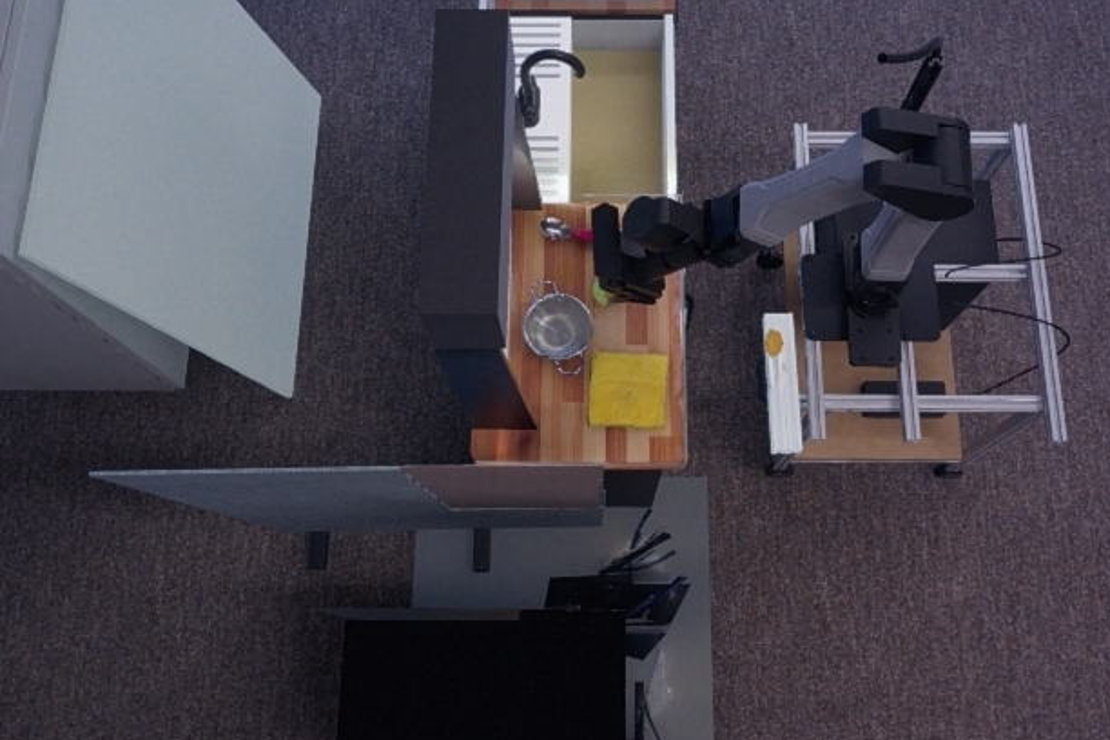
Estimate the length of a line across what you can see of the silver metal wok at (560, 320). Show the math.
Real span: about 9.4 cm
Edges: (536, 353), (577, 299)
Apparent span = sqrt((577 - 536)^2 + (353 - 299)^2) = 68 px
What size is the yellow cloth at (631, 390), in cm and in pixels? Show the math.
Real span: about 10.4 cm
Edges: (589, 388), (665, 392)
Apparent span = sqrt((665 - 589)^2 + (392 - 388)^2) = 76 px
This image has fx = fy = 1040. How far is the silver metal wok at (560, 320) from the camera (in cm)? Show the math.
Depth = focal length * real span / apparent span = 1040 * 9.4 / 68 = 143.8 cm
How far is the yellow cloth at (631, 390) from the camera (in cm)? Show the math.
Depth = focal length * real span / apparent span = 1040 * 10.4 / 76 = 142.3 cm
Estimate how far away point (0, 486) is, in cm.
194.2
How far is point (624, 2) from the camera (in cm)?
161.8
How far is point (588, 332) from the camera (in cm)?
143.7
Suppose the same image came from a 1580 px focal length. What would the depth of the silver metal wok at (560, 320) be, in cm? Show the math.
Depth = focal length * real span / apparent span = 1580 * 9.4 / 68 = 218.4 cm
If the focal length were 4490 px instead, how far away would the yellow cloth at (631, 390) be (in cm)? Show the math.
Depth = focal length * real span / apparent span = 4490 * 10.4 / 76 = 614.4 cm
